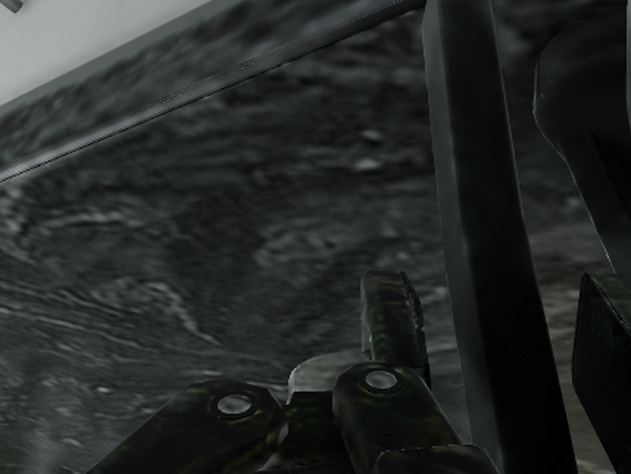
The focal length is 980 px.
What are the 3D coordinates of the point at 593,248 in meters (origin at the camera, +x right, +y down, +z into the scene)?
(0.106, 0.004, 0.380)

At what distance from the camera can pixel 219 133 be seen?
35.3 centimetres

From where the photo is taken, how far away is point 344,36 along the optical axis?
0.301 meters

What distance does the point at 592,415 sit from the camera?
162 millimetres

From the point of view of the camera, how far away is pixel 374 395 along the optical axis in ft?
0.399

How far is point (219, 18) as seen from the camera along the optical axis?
34.2 cm

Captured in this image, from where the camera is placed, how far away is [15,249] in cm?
45.7

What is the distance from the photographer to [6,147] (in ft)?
1.320

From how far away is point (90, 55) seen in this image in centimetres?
42.1

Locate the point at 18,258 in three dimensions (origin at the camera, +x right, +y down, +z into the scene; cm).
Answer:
(-14.2, 1.0, 46.5)

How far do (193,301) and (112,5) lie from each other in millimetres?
144

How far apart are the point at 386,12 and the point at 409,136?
5.8cm

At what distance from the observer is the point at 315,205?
38.4 centimetres

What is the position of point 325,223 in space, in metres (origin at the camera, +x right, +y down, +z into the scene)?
(0.004, -0.006, 0.395)

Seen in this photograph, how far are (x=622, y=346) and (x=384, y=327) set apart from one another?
35 millimetres
